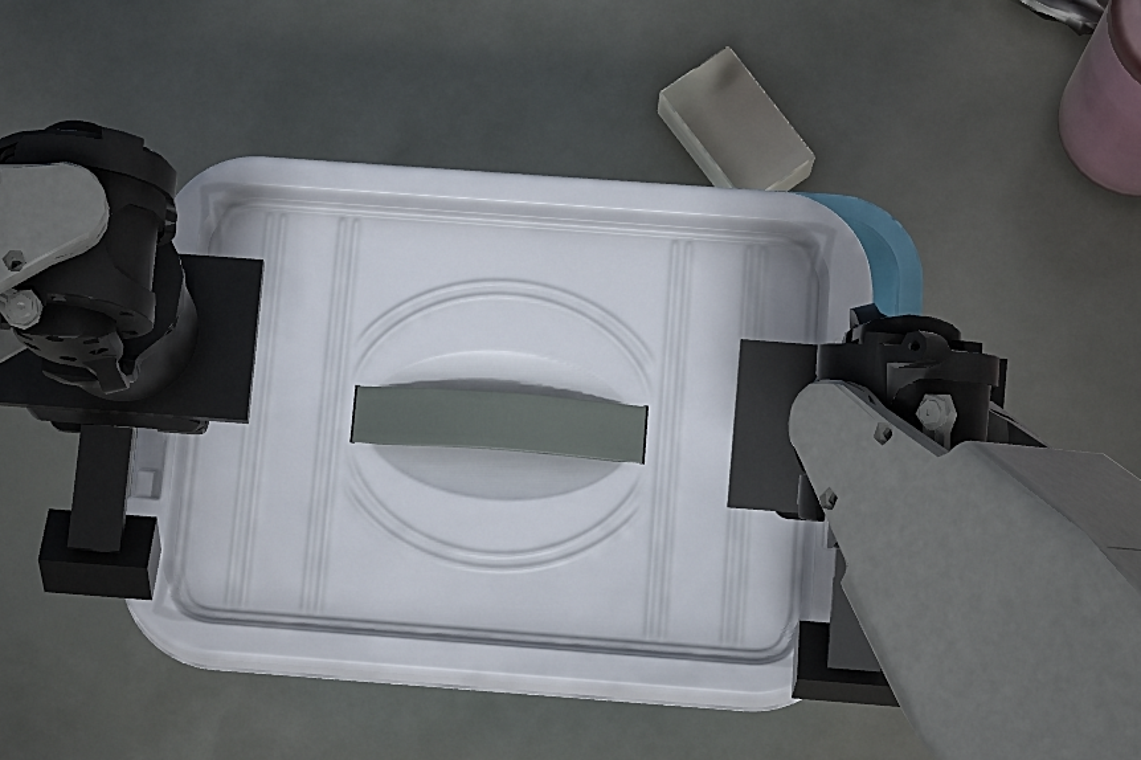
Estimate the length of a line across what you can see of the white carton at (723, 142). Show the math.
Physical size ≈ 5.0 cm
Edge pixels: (696, 164), (773, 103)
Size in pixels = √((773 - 696)² + (164 - 103)²) = 98 px
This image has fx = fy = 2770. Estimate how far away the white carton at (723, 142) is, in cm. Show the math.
Depth = focal length × physical size / size in pixels = 2770 × 5.0 / 98 = 141.3 cm
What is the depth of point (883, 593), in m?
0.89
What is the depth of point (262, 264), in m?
1.08
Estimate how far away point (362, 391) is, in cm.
117.9
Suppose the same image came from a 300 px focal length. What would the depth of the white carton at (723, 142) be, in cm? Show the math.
Depth = focal length × physical size / size in pixels = 300 × 5.0 / 98 = 15.3 cm
